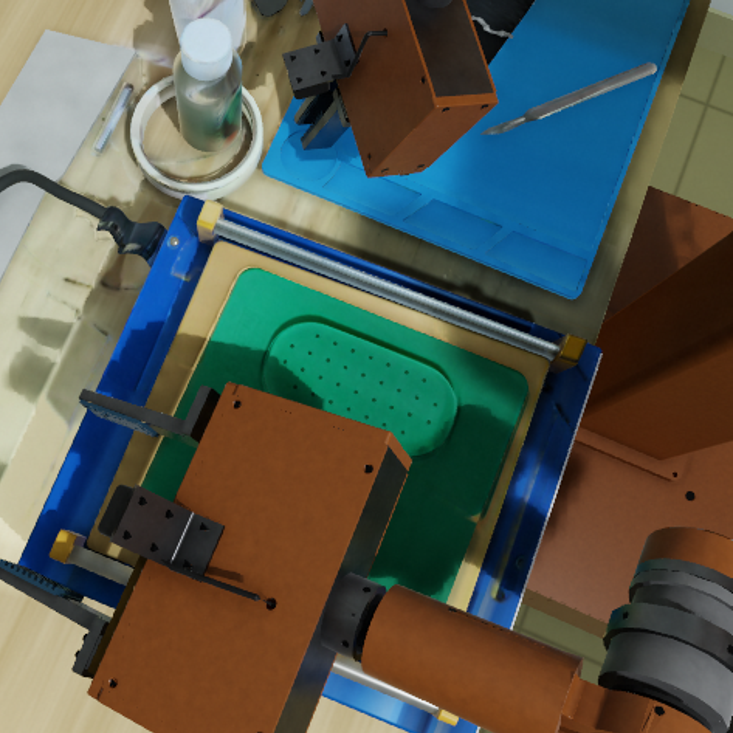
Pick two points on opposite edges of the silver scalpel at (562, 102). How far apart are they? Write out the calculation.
Real size ≈ 15.1 cm
Edges: (481, 134), (655, 66)
Size in the image = √((655 − 481)² + (134 − 66)²) = 187 px
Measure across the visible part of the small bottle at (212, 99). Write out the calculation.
Real size ≈ 4.6 cm
Edges: (177, 99), (241, 99)
Size in the image = 241 − 177 = 64 px
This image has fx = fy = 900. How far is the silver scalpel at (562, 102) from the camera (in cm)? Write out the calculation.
Distance = focal length × real size / size in the image = 900 × 15.1 / 187 = 72.7 cm
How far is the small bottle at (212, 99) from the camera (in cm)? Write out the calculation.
Distance = focal length × real size / size in the image = 900 × 4.6 / 64 = 64.7 cm
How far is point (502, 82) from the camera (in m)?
0.708
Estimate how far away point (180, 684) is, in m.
0.387
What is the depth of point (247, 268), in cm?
54.7
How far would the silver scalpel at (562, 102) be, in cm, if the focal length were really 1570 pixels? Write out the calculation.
Distance = focal length × real size / size in the image = 1570 × 15.1 / 187 = 126.8 cm
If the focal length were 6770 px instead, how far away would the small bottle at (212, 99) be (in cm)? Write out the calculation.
Distance = focal length × real size / size in the image = 6770 × 4.6 / 64 = 486.6 cm
